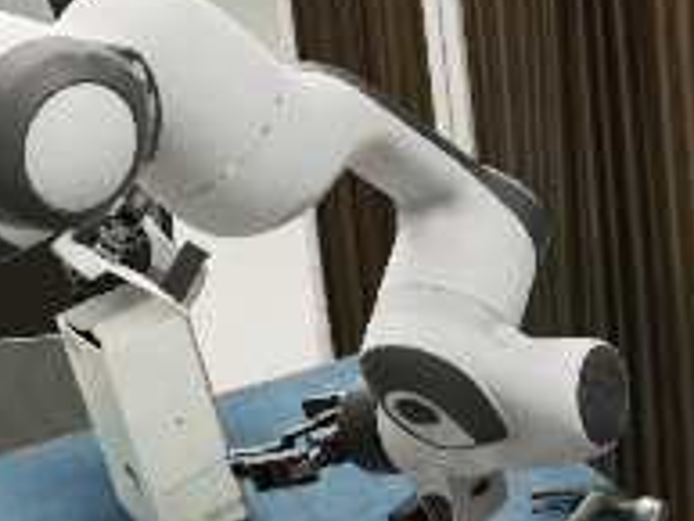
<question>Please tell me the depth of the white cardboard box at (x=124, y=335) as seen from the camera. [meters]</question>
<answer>1.69 meters.</answer>
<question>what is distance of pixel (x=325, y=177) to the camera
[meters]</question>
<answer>1.26 meters.</answer>
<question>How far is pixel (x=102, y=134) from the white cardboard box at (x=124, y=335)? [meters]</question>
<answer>0.62 meters.</answer>
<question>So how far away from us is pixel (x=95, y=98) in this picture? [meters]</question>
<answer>1.08 meters.</answer>
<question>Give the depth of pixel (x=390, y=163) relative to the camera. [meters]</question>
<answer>1.37 meters.</answer>
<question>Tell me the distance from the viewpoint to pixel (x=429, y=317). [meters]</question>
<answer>1.38 meters.</answer>
